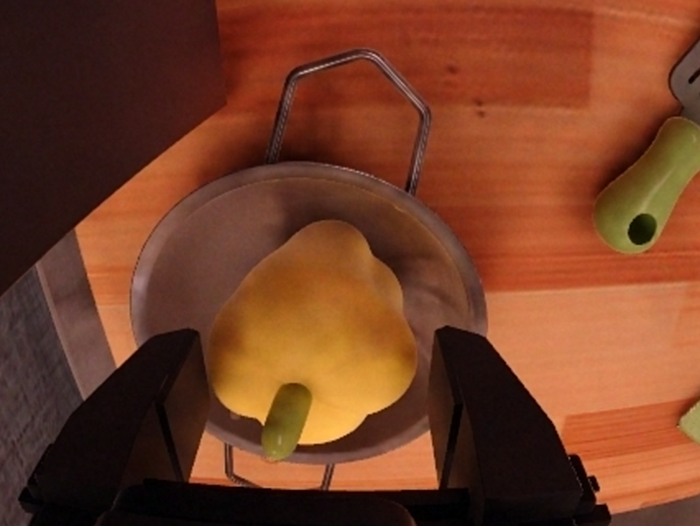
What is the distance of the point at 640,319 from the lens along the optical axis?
0.552ft

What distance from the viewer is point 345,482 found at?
0.208m

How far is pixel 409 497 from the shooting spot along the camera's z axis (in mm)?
76

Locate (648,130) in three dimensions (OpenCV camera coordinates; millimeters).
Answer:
(93, -41, 138)

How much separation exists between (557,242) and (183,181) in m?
0.119

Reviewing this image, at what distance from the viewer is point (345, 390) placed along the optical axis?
10.9 cm

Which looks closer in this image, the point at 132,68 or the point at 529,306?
the point at 132,68

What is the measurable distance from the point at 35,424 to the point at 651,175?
22.7cm

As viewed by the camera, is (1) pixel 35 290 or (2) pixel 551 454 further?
(1) pixel 35 290

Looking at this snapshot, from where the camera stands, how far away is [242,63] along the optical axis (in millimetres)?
134

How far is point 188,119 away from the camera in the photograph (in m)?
0.104

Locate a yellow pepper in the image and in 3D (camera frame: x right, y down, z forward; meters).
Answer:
[294,336], at (-0.011, 0.015, 0.104)

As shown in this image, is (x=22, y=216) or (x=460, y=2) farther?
(x=460, y=2)

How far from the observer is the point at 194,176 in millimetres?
149

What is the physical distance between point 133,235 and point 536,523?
0.143m

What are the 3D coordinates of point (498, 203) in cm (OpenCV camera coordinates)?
(4.5, -1.8, 15.1)

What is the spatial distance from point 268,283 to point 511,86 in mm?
87

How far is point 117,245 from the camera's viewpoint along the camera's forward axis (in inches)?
6.30
